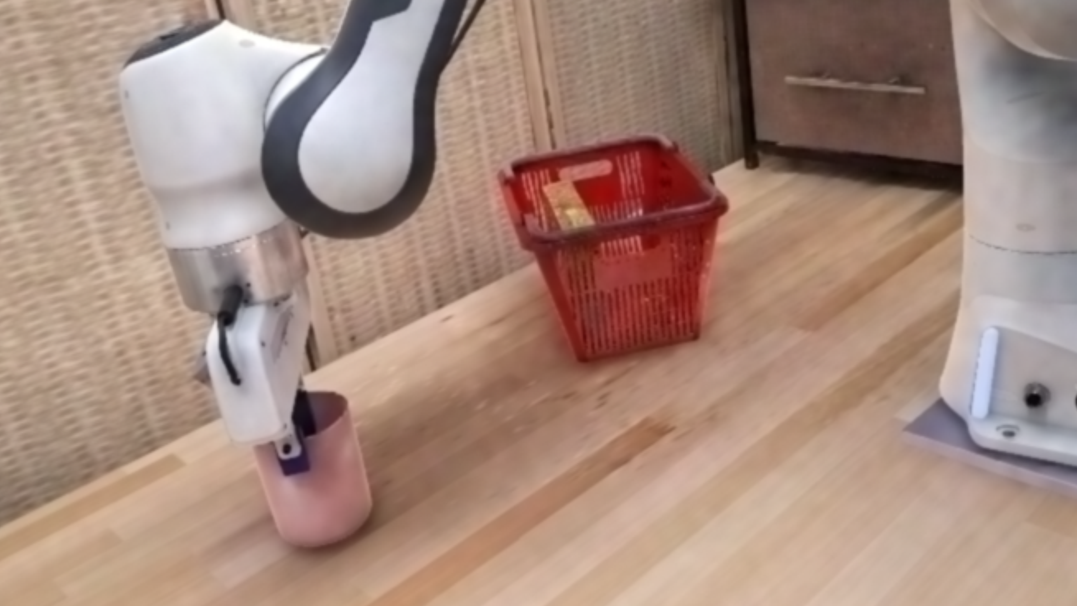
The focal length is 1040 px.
Estimate the red shopping basket's real width, not how big it looks in the image. 171 mm.
Quick one: depth of the red shopping basket? 1178 mm.
